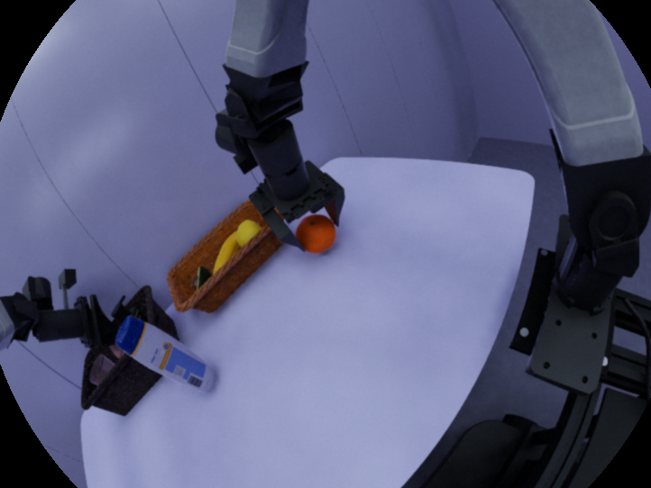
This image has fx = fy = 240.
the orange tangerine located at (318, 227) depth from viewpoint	40 cm
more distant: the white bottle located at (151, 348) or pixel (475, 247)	pixel (475, 247)
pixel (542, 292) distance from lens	17 cm
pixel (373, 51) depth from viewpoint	77 cm
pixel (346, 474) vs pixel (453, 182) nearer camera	pixel (346, 474)
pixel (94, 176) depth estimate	34 cm
